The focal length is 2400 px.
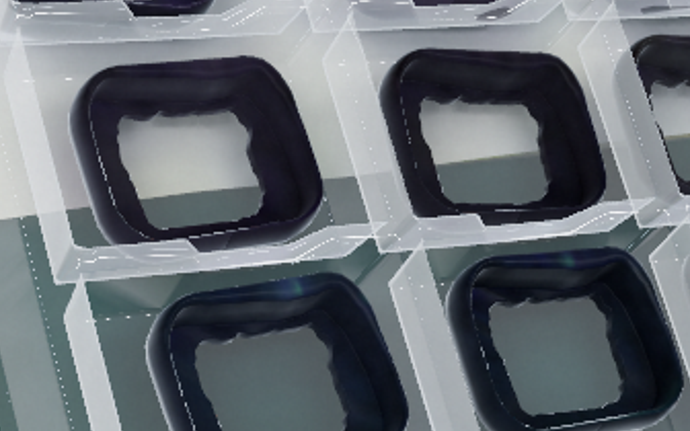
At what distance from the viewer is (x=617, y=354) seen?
1.881ft

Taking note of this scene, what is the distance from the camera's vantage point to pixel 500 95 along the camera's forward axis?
0.593 meters

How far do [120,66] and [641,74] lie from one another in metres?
0.148

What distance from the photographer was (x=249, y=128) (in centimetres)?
55.9

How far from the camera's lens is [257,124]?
1.834 ft

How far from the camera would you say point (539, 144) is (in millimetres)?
594

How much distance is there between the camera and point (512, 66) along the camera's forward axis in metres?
0.585

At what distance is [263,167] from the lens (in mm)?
554

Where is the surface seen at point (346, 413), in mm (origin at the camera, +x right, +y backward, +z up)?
(0, -537, -44)

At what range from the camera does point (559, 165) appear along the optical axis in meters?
0.591

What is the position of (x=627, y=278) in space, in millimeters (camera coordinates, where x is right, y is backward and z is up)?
(68, -575, -15)

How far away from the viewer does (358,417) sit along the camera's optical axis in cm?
53.6

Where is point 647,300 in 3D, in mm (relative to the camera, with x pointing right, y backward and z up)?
(72, -573, -20)
